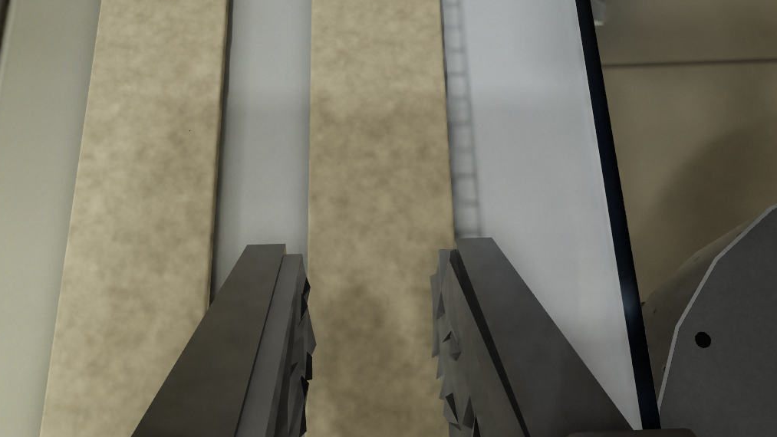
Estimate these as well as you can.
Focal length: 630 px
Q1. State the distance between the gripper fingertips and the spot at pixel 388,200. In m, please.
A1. roughly 0.033 m

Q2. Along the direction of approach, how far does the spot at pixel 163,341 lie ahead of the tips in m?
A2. roughly 0.021 m

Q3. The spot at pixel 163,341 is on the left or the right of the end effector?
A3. left

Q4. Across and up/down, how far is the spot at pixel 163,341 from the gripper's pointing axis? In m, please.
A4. left by 0.032 m; down by 0.017 m

